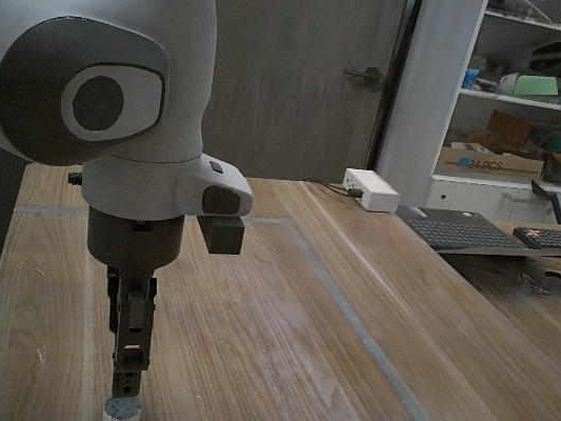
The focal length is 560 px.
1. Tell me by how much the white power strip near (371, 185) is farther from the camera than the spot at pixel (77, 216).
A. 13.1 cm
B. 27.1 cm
B
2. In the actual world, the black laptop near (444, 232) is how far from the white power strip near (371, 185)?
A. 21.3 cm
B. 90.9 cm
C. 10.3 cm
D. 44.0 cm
A
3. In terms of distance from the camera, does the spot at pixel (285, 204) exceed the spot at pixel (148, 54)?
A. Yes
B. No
A
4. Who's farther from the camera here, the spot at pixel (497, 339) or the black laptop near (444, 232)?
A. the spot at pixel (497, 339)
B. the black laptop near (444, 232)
B
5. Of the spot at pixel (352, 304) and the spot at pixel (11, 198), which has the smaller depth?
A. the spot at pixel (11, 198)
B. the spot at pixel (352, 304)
B
